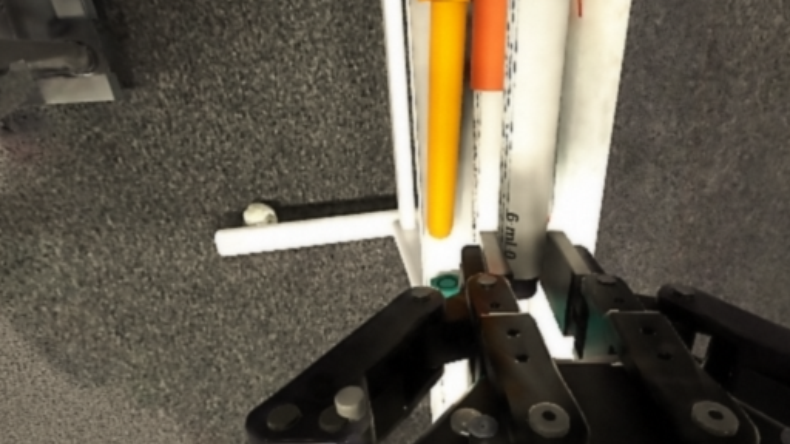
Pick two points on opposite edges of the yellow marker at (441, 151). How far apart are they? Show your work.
Physical size ~ 10.3 cm
Opposite edges: (437, 238), (449, 1)
Size in the image = sqrt((449 - 437)**2 + (238 - 1)**2) = 237 px
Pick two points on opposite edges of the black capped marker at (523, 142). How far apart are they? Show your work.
Physical size ~ 1.7 cm
Opposite edges: (501, 140), (555, 145)
Size in the image = sqrt((555 - 501)**2 + (145 - 140)**2) = 54 px
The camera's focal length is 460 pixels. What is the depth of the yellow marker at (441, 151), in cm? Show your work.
Distance from the camera = focal length * physical size / size in the image = 460 * 10.3 / 237 = 20.0 cm
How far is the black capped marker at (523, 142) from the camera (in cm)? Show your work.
Distance from the camera = focal length * physical size / size in the image = 460 * 1.7 / 54 = 14.5 cm
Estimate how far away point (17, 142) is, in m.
0.832
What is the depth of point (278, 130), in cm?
92.3
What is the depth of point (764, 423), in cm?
8.1
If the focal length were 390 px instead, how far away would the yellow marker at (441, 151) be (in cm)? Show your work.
Distance from the camera = focal length * physical size / size in the image = 390 * 10.3 / 237 = 16.9 cm
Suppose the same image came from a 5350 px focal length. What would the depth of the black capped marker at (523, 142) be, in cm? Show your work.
Distance from the camera = focal length * physical size / size in the image = 5350 * 1.7 / 54 = 168.4 cm
